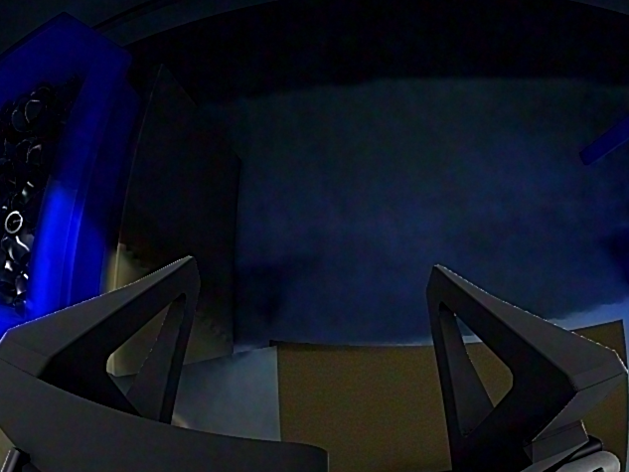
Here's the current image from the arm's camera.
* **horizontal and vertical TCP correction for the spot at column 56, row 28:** Left 12.7 in; up 5.9 in.
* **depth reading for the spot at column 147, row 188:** 15.6 in.
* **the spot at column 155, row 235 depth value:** 16.0 in.
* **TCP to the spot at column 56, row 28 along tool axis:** 9.1 in.
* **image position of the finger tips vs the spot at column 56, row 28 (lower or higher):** Lower.
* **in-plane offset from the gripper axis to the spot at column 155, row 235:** Left 9.4 in; down 6.0 in.
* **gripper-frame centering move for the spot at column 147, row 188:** Left 9.6 in; down 3.5 in.
